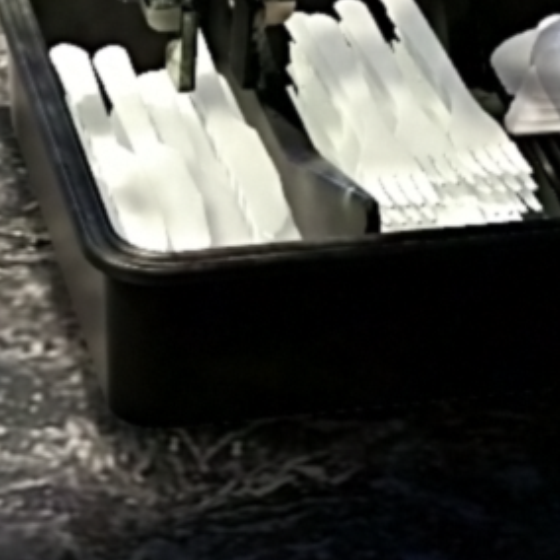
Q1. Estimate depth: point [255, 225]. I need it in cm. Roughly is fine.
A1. 114 centimeters

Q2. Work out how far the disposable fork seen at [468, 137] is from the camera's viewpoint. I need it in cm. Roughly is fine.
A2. 117 centimeters

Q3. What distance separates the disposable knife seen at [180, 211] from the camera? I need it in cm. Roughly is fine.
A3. 114 centimeters

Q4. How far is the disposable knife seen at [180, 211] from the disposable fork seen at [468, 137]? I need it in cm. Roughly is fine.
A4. 11 centimeters

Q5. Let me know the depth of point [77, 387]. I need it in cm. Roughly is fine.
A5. 112 centimeters

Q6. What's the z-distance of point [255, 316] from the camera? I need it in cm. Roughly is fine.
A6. 108 centimeters

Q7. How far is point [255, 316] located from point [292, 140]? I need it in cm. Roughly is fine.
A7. 12 centimeters

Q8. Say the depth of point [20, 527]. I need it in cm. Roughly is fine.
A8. 106 centimeters

